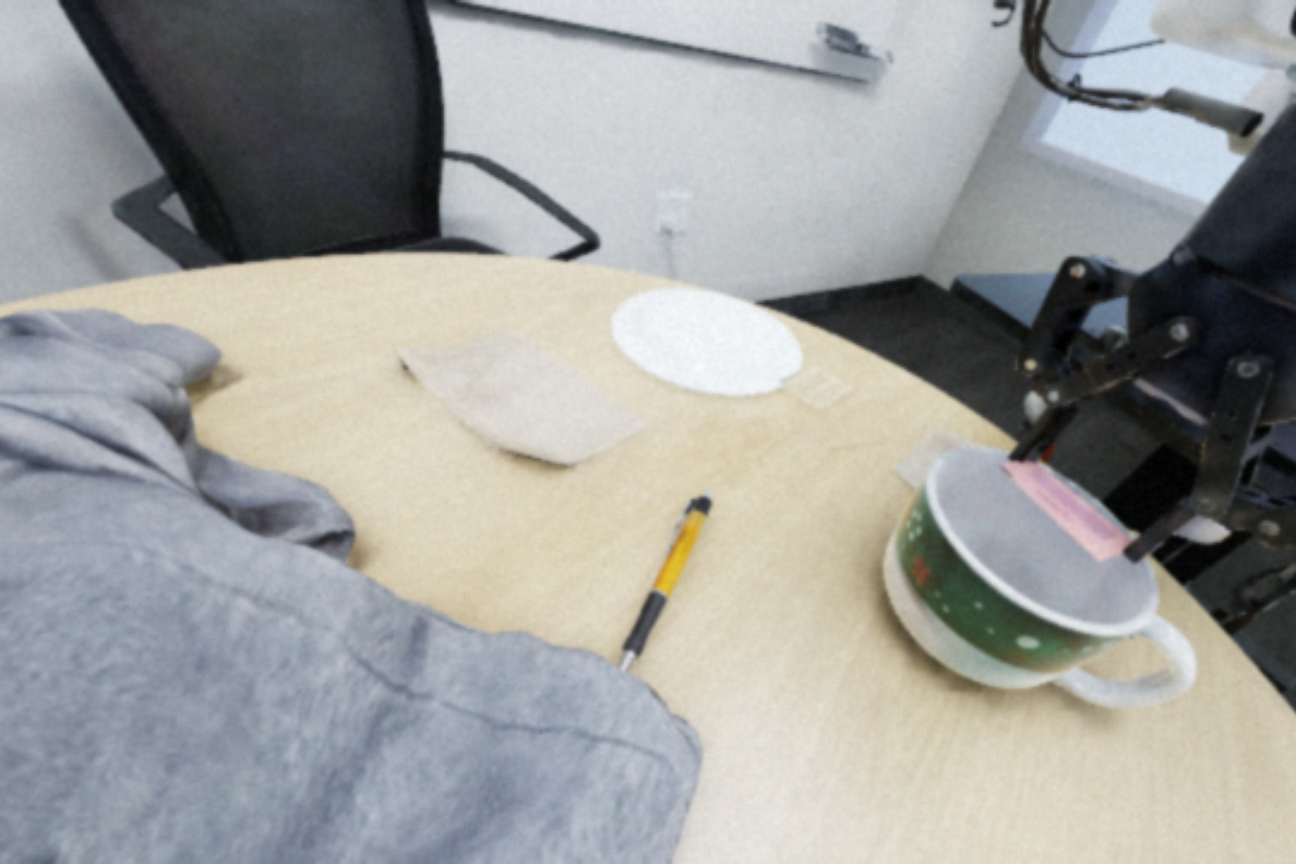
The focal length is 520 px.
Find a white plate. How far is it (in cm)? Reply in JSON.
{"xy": [646, 334], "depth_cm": 47.1}
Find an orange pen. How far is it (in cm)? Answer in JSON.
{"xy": [673, 567], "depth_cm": 29.5}
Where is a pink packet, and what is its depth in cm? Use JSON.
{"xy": [1023, 474], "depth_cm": 27.3}
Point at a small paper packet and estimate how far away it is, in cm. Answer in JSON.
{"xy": [810, 382], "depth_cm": 48.8}
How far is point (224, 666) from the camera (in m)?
0.157
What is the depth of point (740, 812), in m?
0.225
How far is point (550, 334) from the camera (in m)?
0.459
